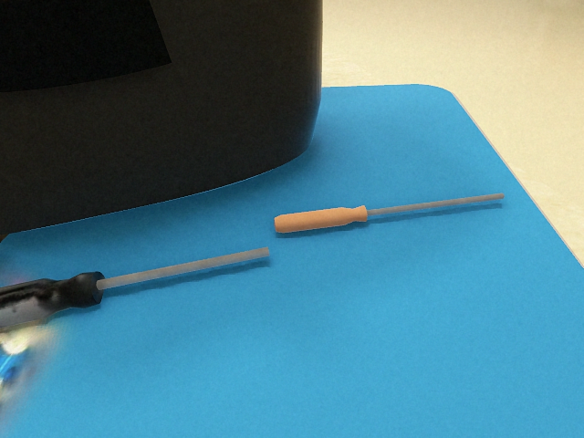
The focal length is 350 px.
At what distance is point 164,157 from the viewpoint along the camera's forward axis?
0.25 m

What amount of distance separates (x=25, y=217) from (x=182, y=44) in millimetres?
167

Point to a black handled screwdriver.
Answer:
(61, 296)

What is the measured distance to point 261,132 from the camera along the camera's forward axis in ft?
0.88

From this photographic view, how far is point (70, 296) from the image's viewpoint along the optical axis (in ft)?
0.67

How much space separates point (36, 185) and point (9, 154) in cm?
2.5

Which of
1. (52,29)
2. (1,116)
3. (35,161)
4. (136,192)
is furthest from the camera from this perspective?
(136,192)

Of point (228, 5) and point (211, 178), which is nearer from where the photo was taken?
point (228, 5)

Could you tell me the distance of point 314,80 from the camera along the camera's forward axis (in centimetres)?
28.4

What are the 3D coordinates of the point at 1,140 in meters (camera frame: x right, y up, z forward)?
(-0.174, 0.047, 0.212)

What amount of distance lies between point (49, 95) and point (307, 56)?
0.17 metres

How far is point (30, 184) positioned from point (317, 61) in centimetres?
22.3

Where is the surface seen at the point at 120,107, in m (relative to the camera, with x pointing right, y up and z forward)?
(-0.106, 0.070, 0.220)

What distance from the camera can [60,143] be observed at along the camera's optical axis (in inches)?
8.78

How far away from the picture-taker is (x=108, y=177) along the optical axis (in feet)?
0.81

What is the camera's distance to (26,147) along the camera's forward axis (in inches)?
8.60

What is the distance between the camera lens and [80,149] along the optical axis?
0.23 meters
